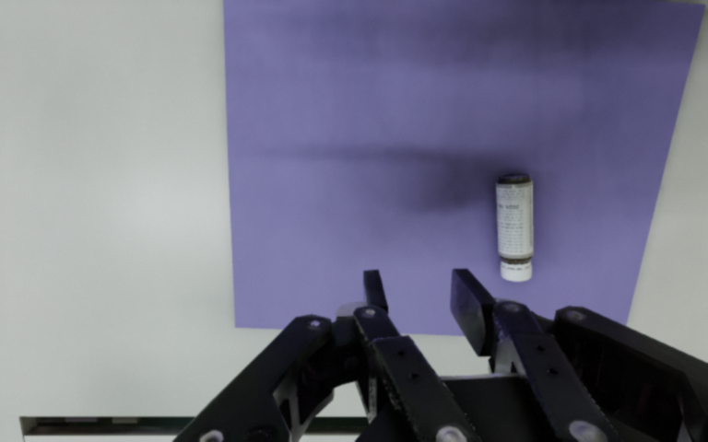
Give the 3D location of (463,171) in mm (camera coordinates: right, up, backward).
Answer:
(82, 37, -274)

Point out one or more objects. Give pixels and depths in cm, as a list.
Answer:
- white bottle [518,204]: 25.8 cm

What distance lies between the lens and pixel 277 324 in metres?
0.297

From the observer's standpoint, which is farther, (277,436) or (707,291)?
(707,291)

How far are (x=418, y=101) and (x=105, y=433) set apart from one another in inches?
15.04

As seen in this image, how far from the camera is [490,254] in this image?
290mm

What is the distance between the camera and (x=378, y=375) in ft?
0.318

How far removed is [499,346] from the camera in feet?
0.380

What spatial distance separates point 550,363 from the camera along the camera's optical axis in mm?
89

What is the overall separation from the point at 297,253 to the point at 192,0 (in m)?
0.188

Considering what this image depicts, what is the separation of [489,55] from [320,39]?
118 millimetres

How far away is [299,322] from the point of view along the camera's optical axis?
118 mm

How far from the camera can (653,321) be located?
1.022 feet

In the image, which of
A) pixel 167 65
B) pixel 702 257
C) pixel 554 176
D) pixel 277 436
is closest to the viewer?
pixel 277 436

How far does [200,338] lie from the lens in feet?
0.985

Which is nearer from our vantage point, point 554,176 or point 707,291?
point 554,176

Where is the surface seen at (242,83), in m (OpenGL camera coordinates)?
(-0.077, 0.096, -0.254)

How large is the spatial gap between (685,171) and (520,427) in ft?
1.023
